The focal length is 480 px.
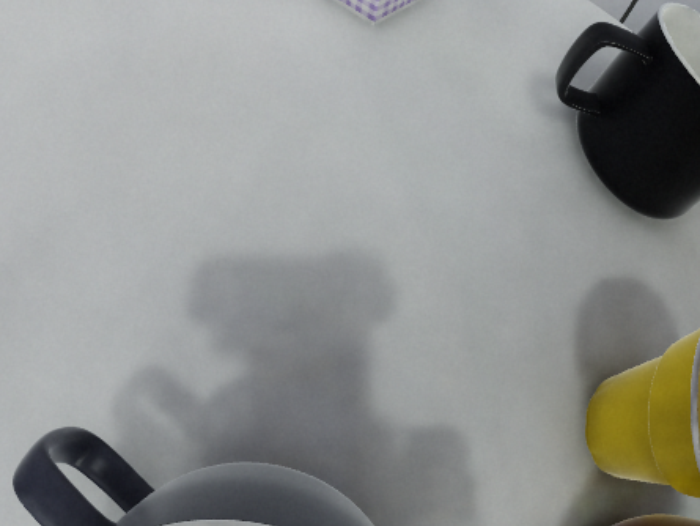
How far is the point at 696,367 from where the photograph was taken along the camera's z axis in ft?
0.40

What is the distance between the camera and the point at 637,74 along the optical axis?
193mm

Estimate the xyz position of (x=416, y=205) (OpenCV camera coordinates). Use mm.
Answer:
(31, -27, 221)

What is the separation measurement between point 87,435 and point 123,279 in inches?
3.20

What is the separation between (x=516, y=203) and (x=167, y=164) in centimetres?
17.3

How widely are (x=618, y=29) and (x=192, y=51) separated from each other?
0.23 meters

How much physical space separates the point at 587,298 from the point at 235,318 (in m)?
0.17

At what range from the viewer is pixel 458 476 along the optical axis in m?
0.18

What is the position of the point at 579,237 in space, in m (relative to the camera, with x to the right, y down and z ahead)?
(0.120, -0.015, 0.228)

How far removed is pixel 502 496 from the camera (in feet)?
0.58

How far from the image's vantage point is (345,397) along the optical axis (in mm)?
185

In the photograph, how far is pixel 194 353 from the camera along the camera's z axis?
18.4cm

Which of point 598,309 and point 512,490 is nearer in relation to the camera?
point 512,490

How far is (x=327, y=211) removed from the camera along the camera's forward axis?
21.5 cm

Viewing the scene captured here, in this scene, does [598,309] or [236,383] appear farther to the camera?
[598,309]

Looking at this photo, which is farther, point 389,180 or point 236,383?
point 389,180

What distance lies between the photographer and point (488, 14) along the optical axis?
286 mm
